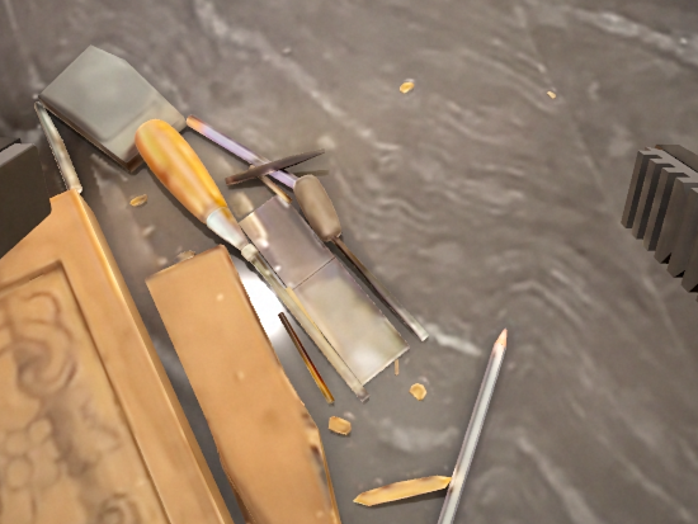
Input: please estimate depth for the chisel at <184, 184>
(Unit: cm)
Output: 41.2 cm
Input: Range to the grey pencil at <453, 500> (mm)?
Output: 349 mm
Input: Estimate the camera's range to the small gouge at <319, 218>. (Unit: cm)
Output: 41.1 cm
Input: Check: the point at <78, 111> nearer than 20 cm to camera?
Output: no
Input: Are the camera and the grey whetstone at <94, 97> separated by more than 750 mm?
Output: no
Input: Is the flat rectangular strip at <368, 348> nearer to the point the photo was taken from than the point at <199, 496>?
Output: no
